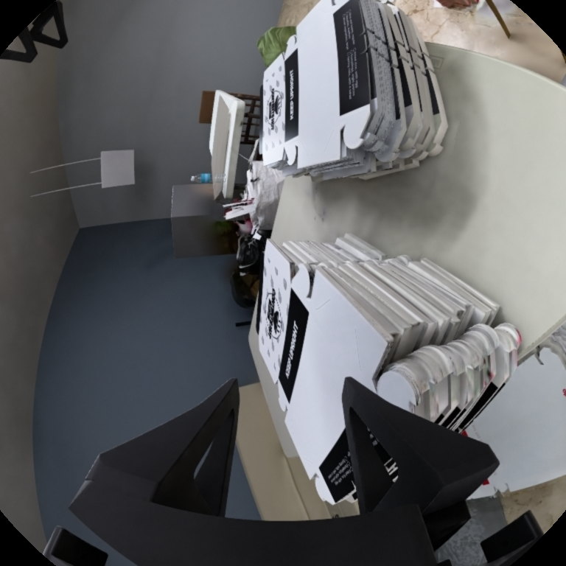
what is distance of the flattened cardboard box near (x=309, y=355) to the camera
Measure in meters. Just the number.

0.253

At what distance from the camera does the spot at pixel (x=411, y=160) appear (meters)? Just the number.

0.245

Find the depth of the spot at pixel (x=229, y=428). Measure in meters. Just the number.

0.091

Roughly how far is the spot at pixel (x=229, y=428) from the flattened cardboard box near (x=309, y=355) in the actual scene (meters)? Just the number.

0.170

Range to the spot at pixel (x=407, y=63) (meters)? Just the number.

0.174

